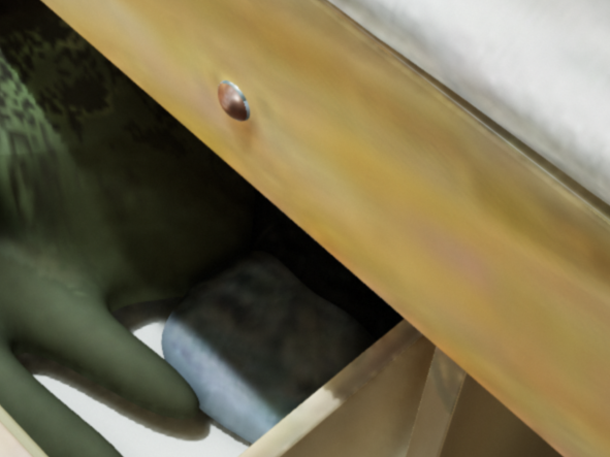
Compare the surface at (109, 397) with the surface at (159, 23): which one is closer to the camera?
The surface at (159, 23) is closer.
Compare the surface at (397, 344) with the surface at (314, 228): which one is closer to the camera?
The surface at (314, 228) is closer.
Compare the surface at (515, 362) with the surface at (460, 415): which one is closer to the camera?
The surface at (515, 362) is closer.
